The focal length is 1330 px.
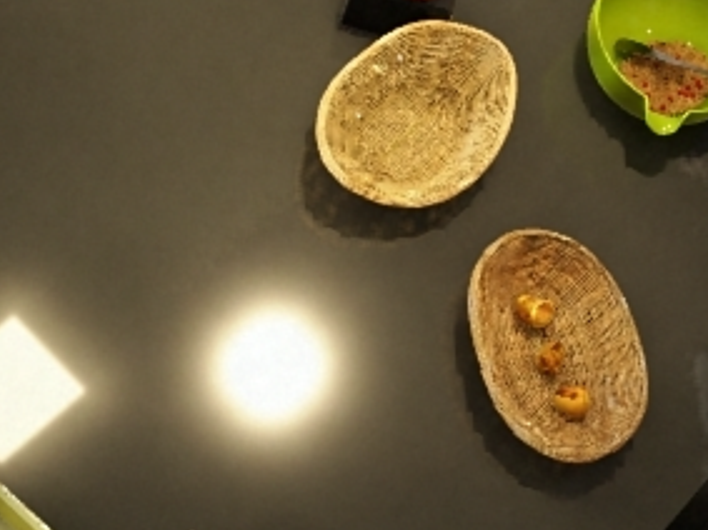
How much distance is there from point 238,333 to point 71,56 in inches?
12.90

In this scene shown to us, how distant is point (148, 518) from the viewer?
1.18 m

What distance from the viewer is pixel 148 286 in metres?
1.25

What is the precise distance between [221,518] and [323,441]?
11.6cm

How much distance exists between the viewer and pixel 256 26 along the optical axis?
1.37 metres

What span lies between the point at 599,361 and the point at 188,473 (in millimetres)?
408

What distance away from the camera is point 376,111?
135.5 centimetres

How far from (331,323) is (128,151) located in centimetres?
25.8

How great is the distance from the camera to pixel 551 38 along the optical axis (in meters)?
1.44

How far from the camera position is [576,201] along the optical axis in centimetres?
137.0

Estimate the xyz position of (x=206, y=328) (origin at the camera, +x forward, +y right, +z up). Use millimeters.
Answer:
(1247, -137, -59)

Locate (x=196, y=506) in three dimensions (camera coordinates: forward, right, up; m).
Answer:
(1.188, -0.138, -0.212)

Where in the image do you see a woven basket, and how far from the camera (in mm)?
(336, 143), 1279 mm

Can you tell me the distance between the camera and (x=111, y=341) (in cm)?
122.5

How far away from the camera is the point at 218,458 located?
1.21m
